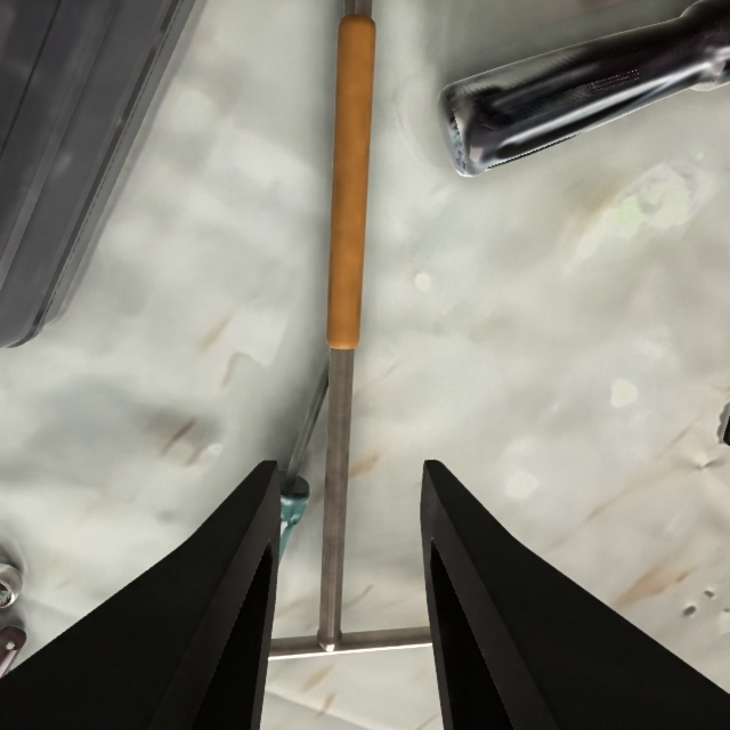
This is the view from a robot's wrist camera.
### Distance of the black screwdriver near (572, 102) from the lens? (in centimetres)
Around 16.1cm

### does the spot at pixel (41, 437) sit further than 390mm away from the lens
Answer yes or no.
No

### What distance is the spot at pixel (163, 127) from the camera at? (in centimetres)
Around 18.4cm

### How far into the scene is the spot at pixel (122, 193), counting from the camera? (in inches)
Around 7.5in

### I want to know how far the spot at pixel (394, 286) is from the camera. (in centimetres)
Around 20.1cm

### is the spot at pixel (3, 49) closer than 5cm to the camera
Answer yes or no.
No

